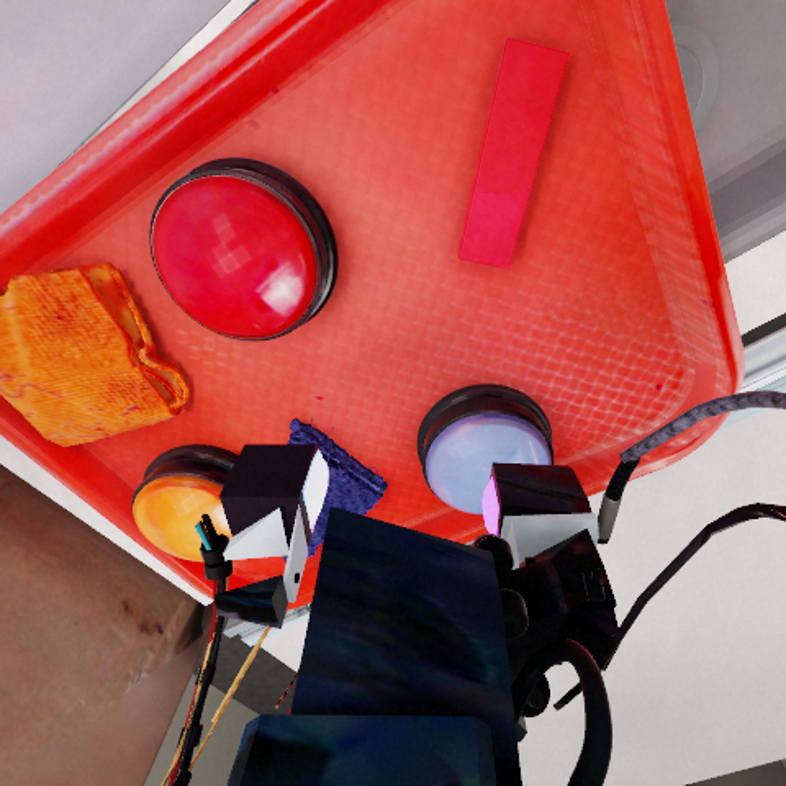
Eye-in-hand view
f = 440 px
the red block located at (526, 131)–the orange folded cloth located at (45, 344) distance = 25 centimeters.
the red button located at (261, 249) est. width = 8 centimeters.
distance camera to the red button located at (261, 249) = 18 centimeters.
